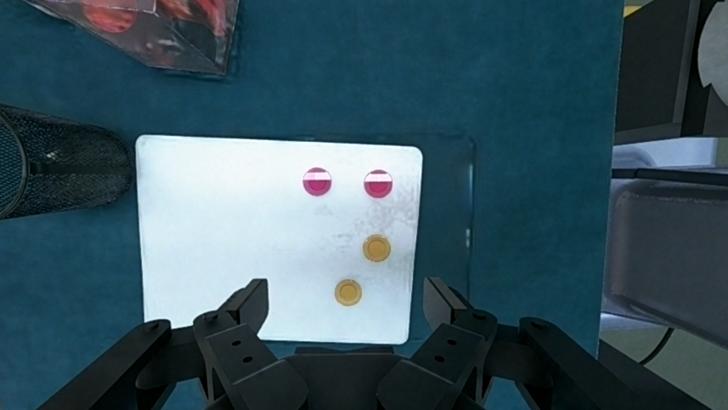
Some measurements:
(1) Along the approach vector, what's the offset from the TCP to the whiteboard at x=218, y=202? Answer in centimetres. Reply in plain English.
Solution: Counting only the direction the gripper points, the whiteboard at x=218, y=202 is ahead of the jaw tips by 13.5 cm.
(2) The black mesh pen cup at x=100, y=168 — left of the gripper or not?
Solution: yes
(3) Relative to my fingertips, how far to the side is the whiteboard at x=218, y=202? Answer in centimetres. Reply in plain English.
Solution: The left/right gap between the gripper fingers and the whiteboard at x=218, y=202 measures 13.7 cm to the left.
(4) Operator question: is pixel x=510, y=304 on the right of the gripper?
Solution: yes
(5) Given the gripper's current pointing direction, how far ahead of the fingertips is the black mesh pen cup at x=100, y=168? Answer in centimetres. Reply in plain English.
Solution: Measured along the approach axis, the fingertips are short of the black mesh pen cup at x=100, y=168 by 9.5 cm.
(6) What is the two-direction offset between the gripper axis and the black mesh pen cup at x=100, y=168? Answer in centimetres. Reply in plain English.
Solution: To line the gripper up with the black mesh pen cup at x=100, y=168 in its own frame, it should move 22.1 cm to the left and 7.1 cm up.
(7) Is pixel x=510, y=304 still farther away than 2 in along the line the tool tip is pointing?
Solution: yes
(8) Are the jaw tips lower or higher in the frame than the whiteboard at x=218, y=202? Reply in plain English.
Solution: The jaw tips are lower in the frame.
